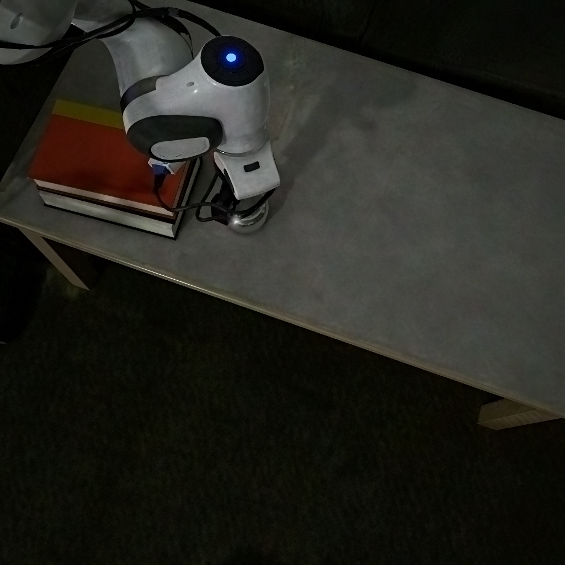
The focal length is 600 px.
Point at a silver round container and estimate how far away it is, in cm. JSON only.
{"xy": [259, 220], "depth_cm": 100.9}
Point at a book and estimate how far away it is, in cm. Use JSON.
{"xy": [117, 216], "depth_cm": 101.0}
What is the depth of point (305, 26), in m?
1.27
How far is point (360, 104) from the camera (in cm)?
113.6
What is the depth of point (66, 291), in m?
1.46
